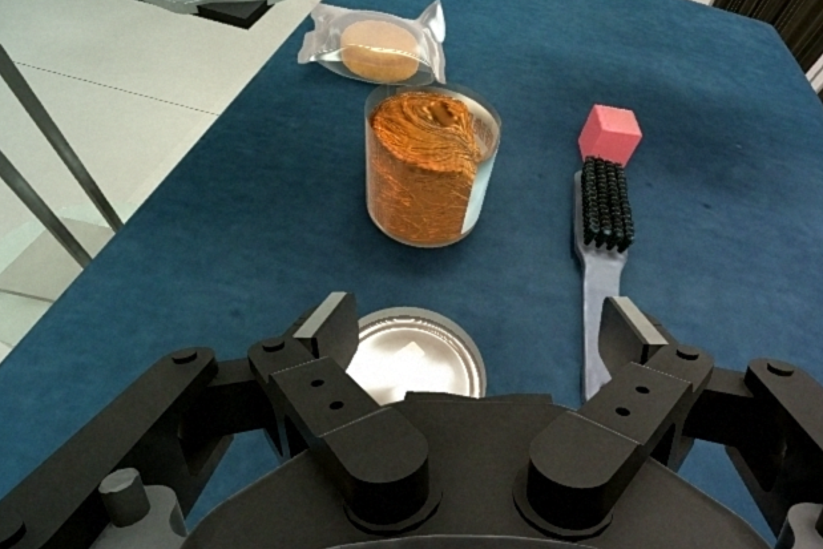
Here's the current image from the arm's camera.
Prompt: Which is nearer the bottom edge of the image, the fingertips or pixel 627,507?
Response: Pixel 627,507

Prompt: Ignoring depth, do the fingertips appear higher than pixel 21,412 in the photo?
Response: Yes

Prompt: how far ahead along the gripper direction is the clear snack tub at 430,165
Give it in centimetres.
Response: Approximately 9.6cm

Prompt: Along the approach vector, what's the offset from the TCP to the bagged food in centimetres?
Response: Approximately 28.2cm

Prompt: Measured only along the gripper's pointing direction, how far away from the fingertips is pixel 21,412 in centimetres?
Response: Approximately 1.2cm

